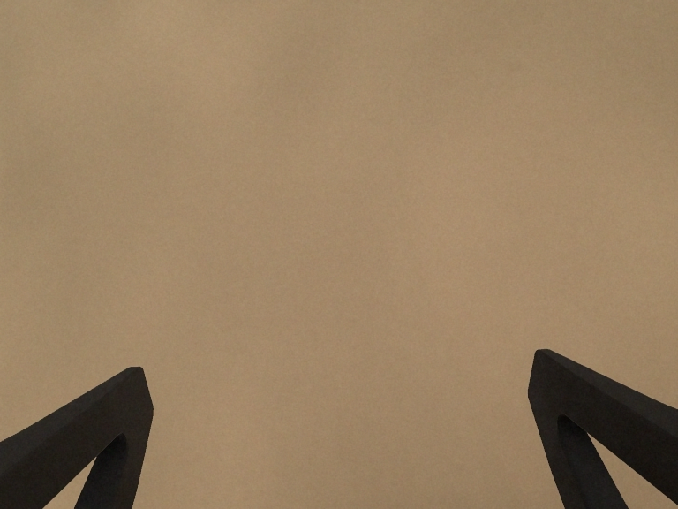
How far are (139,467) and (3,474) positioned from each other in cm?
4.4

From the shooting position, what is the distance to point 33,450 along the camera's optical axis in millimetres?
73

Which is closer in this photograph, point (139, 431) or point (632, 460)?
point (632, 460)

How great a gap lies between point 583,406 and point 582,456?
15mm

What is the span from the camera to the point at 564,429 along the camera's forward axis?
0.103 meters

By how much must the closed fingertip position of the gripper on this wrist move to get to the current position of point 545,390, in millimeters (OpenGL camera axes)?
(45, -1, 7)

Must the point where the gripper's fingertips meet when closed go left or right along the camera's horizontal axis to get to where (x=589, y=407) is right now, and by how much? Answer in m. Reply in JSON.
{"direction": "right", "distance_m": 0.045}

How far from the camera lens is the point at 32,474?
0.072m

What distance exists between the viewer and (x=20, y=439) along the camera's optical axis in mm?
76

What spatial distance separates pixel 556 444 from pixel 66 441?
0.307 ft

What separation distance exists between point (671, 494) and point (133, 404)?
98 mm

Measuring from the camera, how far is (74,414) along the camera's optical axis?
85 millimetres

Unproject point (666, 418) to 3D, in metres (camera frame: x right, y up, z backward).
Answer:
(0.050, -0.025, -0.075)

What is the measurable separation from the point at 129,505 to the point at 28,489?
3.6 centimetres

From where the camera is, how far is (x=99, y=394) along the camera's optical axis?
0.094 metres

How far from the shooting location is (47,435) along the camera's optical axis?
0.254 feet

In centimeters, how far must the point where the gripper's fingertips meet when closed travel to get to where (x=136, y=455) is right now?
4.7

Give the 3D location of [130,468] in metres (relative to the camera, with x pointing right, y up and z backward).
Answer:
(-0.043, -0.045, -0.102)

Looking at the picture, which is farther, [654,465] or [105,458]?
[105,458]

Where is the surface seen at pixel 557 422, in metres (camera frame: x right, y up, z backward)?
(0.046, -0.035, -0.103)

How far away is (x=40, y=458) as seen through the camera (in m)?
0.074

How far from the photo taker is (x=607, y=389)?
0.087 metres

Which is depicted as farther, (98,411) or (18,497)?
(98,411)

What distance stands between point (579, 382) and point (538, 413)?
23mm
